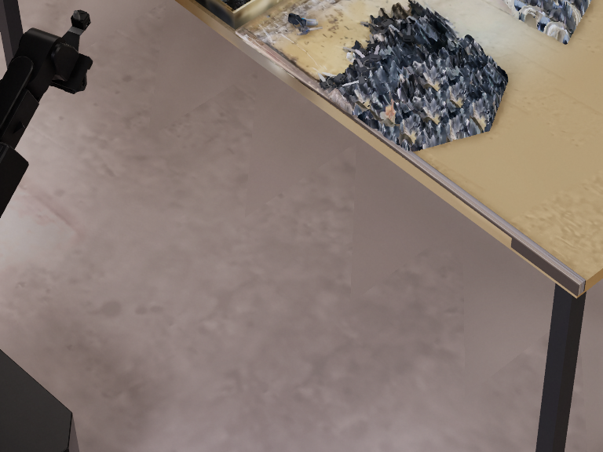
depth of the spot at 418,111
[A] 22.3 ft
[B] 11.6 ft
B

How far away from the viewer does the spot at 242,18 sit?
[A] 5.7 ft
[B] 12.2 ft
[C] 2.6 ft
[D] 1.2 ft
B

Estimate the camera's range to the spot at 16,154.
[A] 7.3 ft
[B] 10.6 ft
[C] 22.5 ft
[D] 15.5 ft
B

